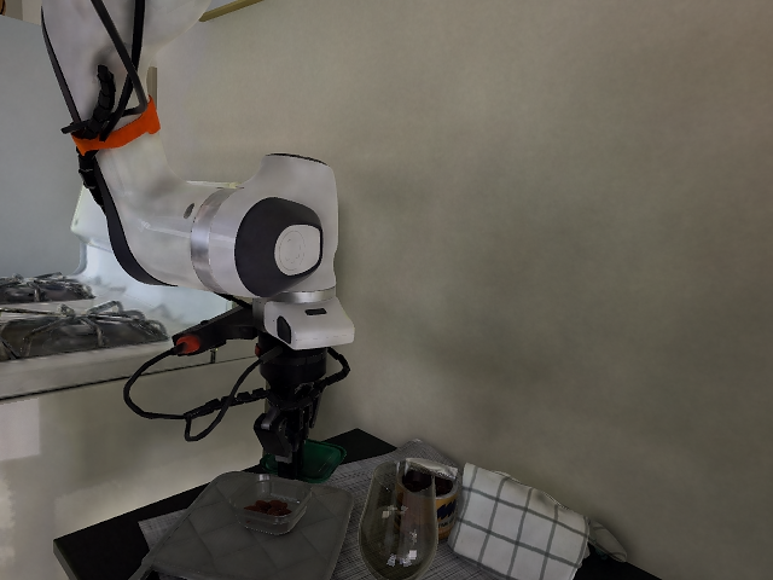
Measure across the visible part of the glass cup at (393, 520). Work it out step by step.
Real size ≈ 8.5 cm
Edges: (359, 520), (436, 520)
Apparent size = 436 - 359 = 77 px
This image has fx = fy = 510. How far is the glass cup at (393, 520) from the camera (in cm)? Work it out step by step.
Depth = focal length × real size / apparent size = 510 × 8.5 / 77 = 56.3 cm
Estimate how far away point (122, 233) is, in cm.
44.6
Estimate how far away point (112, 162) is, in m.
0.413
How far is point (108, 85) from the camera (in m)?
0.339
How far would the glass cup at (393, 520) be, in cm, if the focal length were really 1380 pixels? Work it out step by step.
Depth = focal length × real size / apparent size = 1380 × 8.5 / 77 = 152.3 cm
